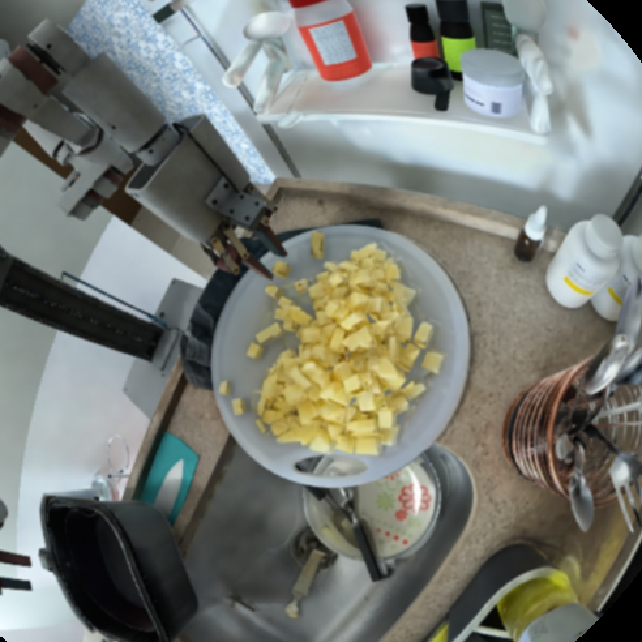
Prompt: Would the copper wire cutlery holder @ (548, 478) be farther from the viewpoint than the white plastic bottle @ (585, 269)?
Response: no

Prompt: From the camera, how far is the dark grey sink caddy @ (512, 559)? I need it in millimeters. Leave out the unit.
Response: 179

Prompt: how far away is the black air fryer basket @ (146, 536) from the camera in this shot
I need it in millimeters. Leave out the unit.
Response: 259

Prompt: Determine whether the teal mat @ (167, 458) or pixel (504, 106) is closer to the camera.
Response: pixel (504, 106)

Prompt: Distance of pixel (506, 513) from the lens? I need it in millimeters. Leave out the unit.
Response: 228

Prompt: Pixel (336, 600) and pixel (574, 360): which one is nearer to the camera?
Response: pixel (574, 360)

